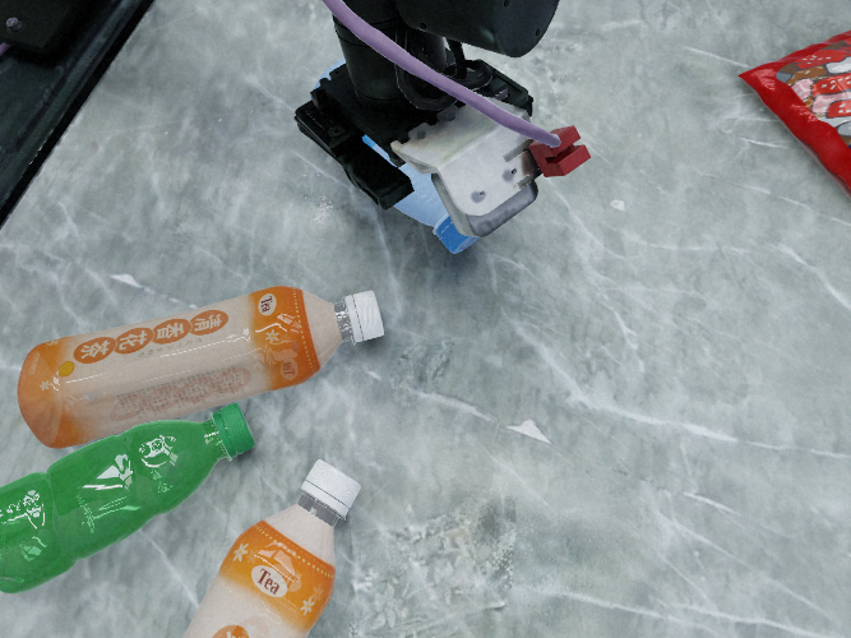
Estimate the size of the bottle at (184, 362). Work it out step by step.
Real size ≈ 20.7 cm
Opposite edges: (17, 404), (359, 319)
Size in the image = sqrt((359 - 17)^2 + (404 - 319)^2) = 352 px
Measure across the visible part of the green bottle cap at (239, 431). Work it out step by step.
Real size ≈ 2.9 cm
Opposite edges: (228, 405), (247, 450)
Size in the image = sqrt((247 - 228)^2 + (450 - 405)^2) = 49 px
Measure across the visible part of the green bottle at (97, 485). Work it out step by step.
Real size ≈ 5.8 cm
Opposite edges: (79, 449), (124, 539)
Size in the image = sqrt((124 - 79)^2 + (539 - 449)^2) = 101 px
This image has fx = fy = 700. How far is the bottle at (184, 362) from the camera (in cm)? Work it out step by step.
Depth = focal length * real size / size in the image = 700 * 20.7 / 352 = 41.2 cm
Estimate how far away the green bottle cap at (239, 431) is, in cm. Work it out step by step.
Depth = focal length * real size / size in the image = 700 * 2.9 / 49 = 41.4 cm
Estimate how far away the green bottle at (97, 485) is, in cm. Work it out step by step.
Depth = focal length * real size / size in the image = 700 * 5.8 / 101 = 40.2 cm
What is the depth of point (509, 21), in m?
0.300
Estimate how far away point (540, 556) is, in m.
0.412
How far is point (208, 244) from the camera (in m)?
0.520
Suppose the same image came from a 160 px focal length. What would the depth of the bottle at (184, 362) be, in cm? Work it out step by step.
Depth = focal length * real size / size in the image = 160 * 20.7 / 352 = 9.4 cm
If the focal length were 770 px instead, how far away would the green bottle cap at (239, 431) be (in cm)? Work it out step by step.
Depth = focal length * real size / size in the image = 770 * 2.9 / 49 = 45.6 cm
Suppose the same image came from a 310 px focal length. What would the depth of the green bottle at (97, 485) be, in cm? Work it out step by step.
Depth = focal length * real size / size in the image = 310 * 5.8 / 101 = 17.8 cm
